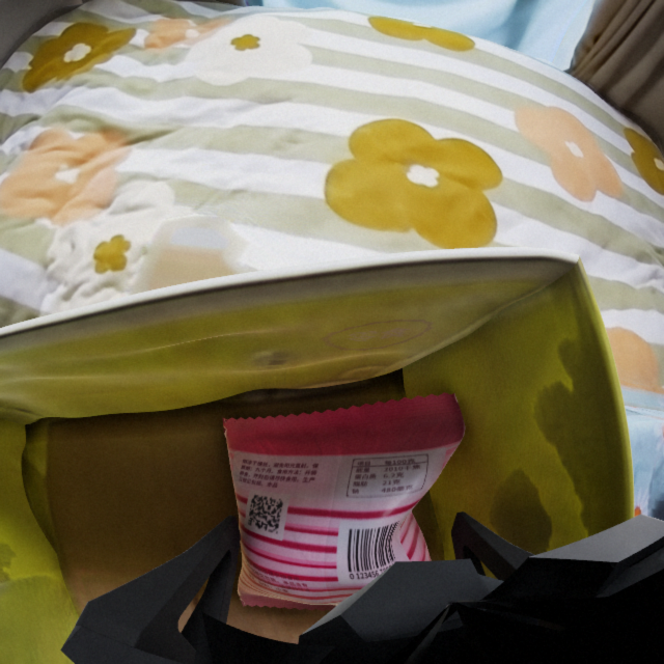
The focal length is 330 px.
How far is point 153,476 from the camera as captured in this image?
0.536 feet

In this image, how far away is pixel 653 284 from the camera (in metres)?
0.436

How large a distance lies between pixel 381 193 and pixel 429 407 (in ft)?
1.301

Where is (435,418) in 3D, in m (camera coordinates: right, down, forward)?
(0.044, 0.037, 0.132)

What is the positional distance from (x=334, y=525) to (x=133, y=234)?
0.462 meters

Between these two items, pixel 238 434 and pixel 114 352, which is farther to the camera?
pixel 238 434

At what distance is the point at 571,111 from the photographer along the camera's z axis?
53.4 centimetres

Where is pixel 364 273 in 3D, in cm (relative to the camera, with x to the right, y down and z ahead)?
(0.7, -1.2, 6.7)

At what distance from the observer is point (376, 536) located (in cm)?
10.0

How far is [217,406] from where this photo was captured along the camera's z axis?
0.173 metres

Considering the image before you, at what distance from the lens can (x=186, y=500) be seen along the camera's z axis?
16.0cm

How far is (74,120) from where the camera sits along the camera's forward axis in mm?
419

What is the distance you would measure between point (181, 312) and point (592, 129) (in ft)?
3.175

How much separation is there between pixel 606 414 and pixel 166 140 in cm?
67.3

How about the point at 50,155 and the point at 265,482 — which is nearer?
the point at 265,482

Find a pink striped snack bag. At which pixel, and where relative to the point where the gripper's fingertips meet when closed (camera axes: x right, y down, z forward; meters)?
[298,532], offset (-0.019, -0.005, -0.010)

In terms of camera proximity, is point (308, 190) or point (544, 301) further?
point (308, 190)

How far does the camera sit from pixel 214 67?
0.501m
